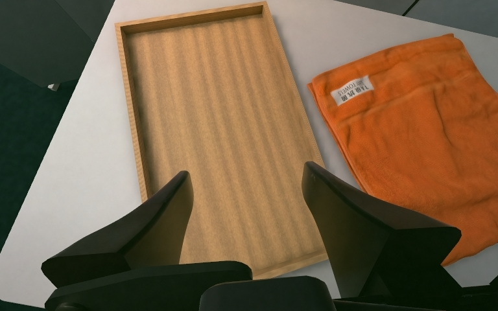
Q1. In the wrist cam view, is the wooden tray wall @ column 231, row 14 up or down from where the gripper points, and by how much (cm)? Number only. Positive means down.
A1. -12.2

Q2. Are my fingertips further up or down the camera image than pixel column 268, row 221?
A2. up

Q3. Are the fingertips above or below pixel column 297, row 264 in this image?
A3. above

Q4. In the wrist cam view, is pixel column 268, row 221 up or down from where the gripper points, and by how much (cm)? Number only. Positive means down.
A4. 14.8

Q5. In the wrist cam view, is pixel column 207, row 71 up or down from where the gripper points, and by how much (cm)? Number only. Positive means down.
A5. -3.6

